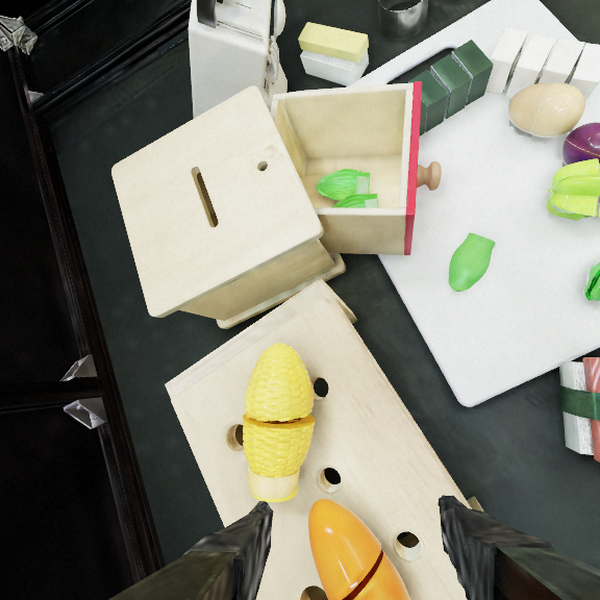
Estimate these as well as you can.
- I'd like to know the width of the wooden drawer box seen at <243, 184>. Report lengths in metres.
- My estimate is 0.150m.
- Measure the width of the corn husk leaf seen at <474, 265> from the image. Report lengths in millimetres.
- Approximately 33mm.
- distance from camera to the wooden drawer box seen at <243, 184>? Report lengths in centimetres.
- Roughly 25.7cm from the viewpoint.
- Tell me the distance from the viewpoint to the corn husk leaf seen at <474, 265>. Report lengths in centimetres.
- Looks like 29.8cm.
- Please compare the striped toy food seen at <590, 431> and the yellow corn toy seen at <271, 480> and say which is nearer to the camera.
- That would be the yellow corn toy.
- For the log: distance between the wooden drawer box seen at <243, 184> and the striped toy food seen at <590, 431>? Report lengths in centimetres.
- Estimated: 32.7cm.
